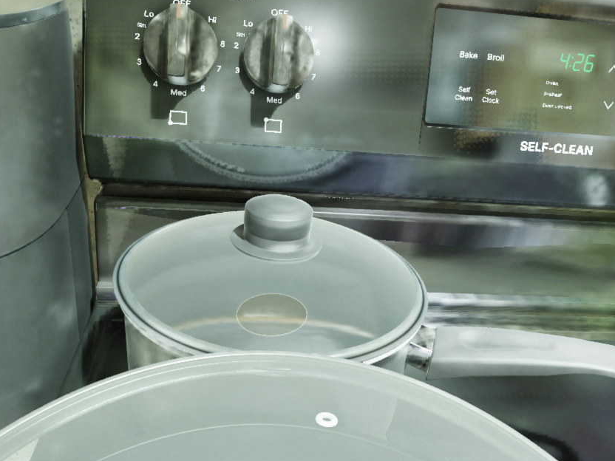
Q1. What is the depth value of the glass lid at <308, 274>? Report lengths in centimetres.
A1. 31.7 centimetres

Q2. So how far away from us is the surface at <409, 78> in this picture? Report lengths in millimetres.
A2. 439 millimetres

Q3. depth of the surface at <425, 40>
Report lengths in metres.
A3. 0.436 metres

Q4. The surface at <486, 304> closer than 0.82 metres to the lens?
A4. yes

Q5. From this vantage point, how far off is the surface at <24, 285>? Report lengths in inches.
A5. 13.7 inches

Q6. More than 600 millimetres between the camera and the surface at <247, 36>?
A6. no

